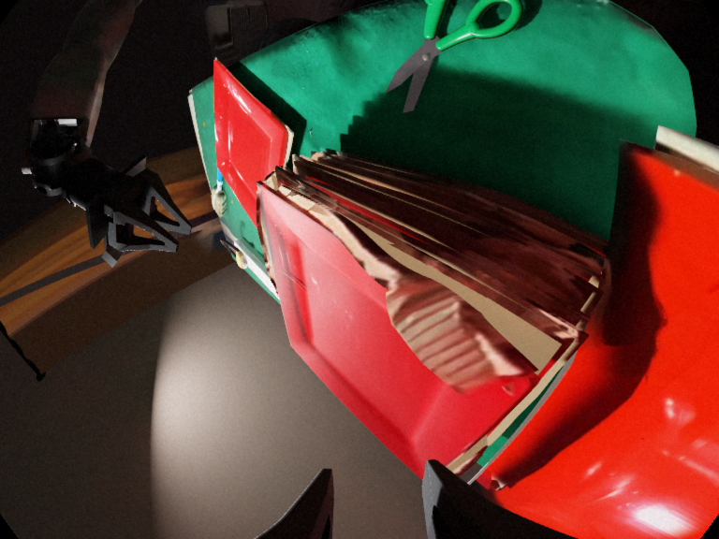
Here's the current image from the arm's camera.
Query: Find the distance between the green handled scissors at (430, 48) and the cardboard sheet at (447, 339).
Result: 7.0 inches
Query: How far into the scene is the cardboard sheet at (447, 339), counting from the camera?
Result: 4.7 inches
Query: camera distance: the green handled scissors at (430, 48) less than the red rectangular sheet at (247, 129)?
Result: yep
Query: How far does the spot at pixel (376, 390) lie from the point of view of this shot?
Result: 10.5 inches
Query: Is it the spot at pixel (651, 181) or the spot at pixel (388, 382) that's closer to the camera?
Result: the spot at pixel (651, 181)
